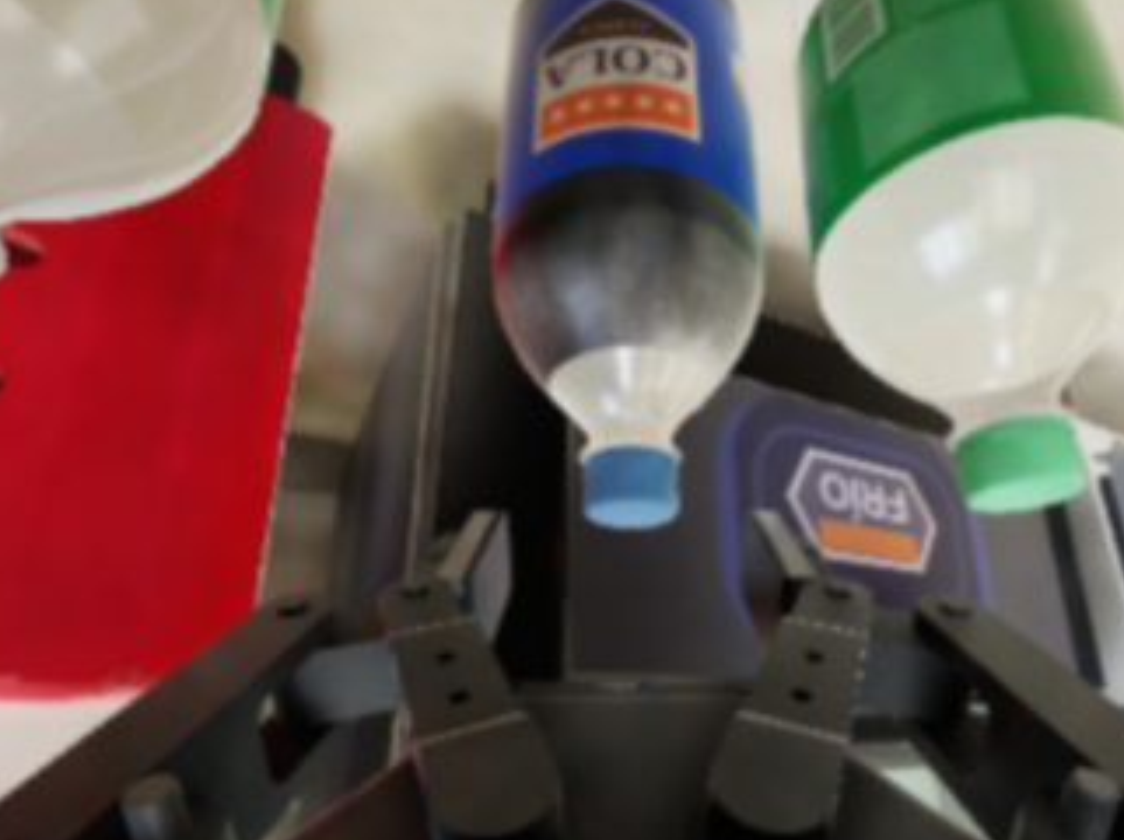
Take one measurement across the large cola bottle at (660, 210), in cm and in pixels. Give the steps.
True span ~ 8.5 cm
Endpoints: (493, 210), (758, 210)
Span in the image = 758 - 493 = 265 px
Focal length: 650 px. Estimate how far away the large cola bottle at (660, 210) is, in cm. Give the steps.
Depth = focal length * true span / span in the image = 650 * 8.5 / 265 = 20.8 cm
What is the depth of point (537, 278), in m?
0.194
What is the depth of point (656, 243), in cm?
18.5
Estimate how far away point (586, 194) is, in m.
0.186
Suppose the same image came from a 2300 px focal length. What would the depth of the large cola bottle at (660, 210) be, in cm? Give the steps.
Depth = focal length * true span / span in the image = 2300 * 8.5 / 265 = 73.8 cm
